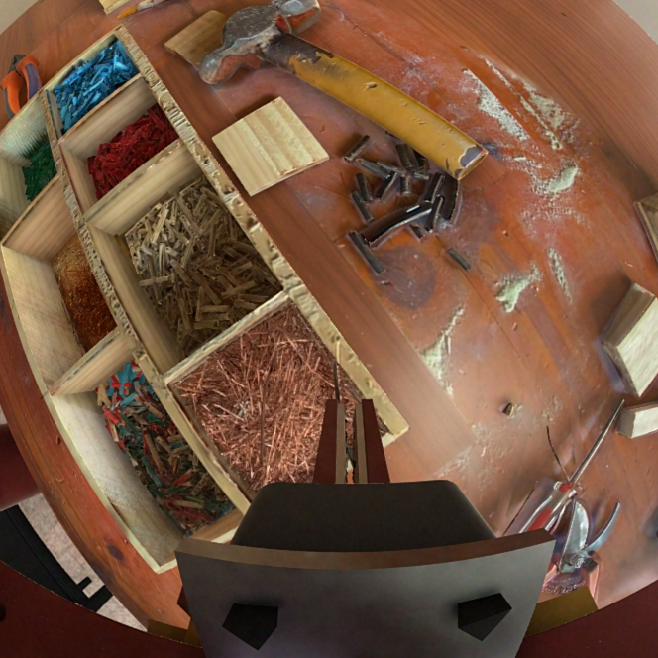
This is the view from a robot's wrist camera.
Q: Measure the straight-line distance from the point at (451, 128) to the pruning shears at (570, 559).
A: 11.6 inches.
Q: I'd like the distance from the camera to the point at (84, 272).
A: 7.3 inches.
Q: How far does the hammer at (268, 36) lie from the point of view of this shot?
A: 6.8 inches.
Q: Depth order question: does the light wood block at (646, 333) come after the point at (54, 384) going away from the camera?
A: Yes.
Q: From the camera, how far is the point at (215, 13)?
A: 8.0 inches.
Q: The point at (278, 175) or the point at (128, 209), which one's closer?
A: The point at (128, 209).
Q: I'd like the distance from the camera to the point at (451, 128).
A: 6.7 inches.
